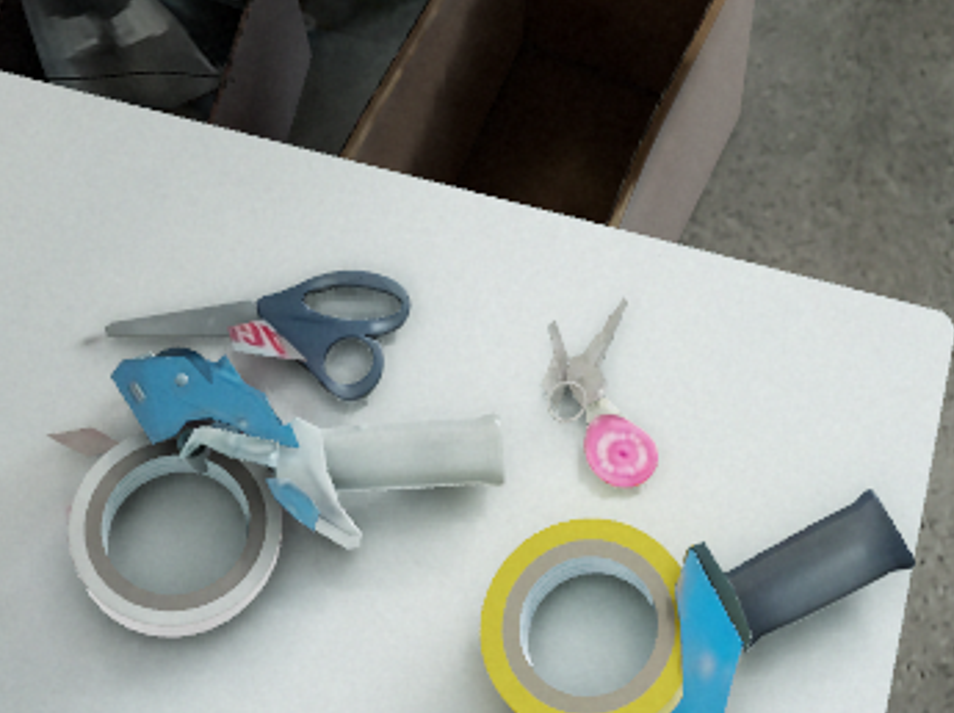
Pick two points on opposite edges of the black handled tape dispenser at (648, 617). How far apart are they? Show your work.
Actual span ≈ 20.5 cm
Edges: (478, 634), (843, 599)
Span in the image = √((843 − 478)² + (634 − 599)²) = 367 px
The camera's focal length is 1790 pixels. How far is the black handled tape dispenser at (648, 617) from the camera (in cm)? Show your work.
Depth = focal length × actual span / span in the image = 1790 × 20.5 / 367 = 100.0 cm
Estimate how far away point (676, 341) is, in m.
1.08
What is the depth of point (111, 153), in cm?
108.7
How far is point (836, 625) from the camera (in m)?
1.04
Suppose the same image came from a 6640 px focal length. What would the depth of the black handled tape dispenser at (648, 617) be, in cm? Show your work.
Depth = focal length × actual span / span in the image = 6640 × 20.5 / 367 = 370.9 cm
